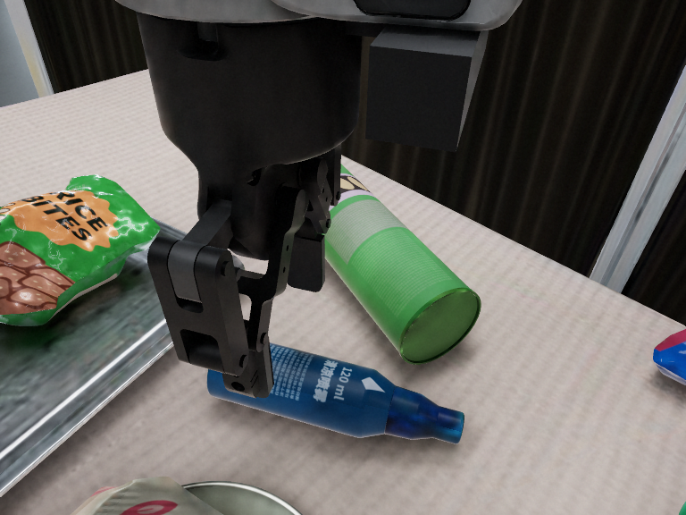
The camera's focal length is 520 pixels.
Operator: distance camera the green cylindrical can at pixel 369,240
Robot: 0.380m.
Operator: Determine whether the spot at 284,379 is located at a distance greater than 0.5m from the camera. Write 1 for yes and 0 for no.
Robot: 0
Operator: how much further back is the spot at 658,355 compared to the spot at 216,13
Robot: 0.214m.
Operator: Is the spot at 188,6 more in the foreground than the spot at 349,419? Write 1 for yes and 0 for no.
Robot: 1
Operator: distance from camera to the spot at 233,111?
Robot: 0.162m.
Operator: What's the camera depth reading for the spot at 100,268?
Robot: 0.391m.
